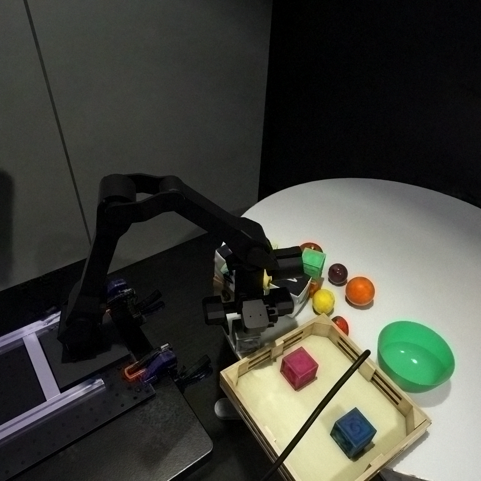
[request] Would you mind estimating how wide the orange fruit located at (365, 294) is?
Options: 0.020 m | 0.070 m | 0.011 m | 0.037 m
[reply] 0.070 m
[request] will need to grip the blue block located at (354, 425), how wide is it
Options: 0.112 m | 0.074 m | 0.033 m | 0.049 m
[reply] 0.074 m
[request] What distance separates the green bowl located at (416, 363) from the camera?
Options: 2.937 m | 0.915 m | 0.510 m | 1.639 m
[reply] 0.915 m
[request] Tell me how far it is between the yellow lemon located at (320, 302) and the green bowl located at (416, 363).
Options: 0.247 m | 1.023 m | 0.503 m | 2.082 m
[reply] 0.247 m
